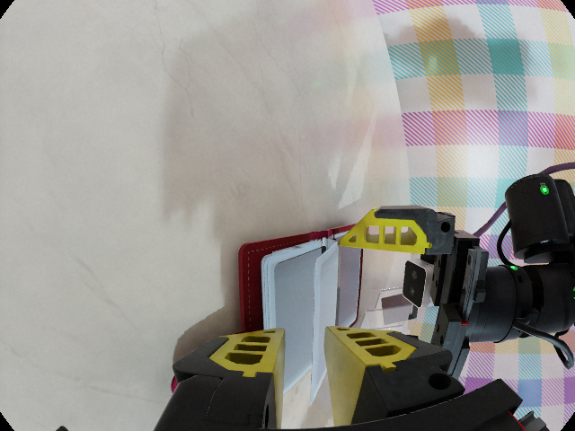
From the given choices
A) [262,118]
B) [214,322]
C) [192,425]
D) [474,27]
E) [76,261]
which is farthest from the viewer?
[474,27]

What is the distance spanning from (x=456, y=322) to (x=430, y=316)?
28.33 inches

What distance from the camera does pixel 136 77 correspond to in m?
0.061

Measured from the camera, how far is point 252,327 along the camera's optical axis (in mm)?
109

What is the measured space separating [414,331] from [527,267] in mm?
653

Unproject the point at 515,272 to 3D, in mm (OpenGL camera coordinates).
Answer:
(154, -39, -107)

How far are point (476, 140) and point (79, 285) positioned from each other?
2.255ft

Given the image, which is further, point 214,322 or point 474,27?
point 474,27

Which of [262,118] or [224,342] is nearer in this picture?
[224,342]

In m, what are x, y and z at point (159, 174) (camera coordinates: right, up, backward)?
(-0.044, 0.014, -0.074)

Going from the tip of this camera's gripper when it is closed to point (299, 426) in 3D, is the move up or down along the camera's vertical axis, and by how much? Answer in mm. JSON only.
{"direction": "down", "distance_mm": 142}

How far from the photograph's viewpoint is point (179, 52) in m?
0.073

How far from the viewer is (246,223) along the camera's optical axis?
110 mm

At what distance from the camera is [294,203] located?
14.1cm

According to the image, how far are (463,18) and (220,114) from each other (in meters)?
0.624

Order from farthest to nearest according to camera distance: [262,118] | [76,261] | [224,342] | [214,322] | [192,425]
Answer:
[262,118], [214,322], [224,342], [76,261], [192,425]

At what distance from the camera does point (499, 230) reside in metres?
0.497

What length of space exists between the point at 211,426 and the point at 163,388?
6.9 centimetres

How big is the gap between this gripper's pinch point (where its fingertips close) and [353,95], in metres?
0.225

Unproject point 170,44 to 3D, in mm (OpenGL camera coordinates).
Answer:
(-46, 67, -69)

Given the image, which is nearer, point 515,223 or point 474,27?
point 515,223

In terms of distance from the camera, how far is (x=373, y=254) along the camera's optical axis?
0.951ft

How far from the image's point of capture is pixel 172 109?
76mm

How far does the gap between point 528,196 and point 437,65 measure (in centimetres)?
47.0

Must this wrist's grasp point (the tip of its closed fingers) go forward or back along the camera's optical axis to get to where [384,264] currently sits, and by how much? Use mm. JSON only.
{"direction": "forward", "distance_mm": 239}

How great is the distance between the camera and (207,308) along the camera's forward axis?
0.303 ft

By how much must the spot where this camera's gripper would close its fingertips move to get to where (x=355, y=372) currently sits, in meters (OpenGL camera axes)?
(0.011, 0.016, 0.053)
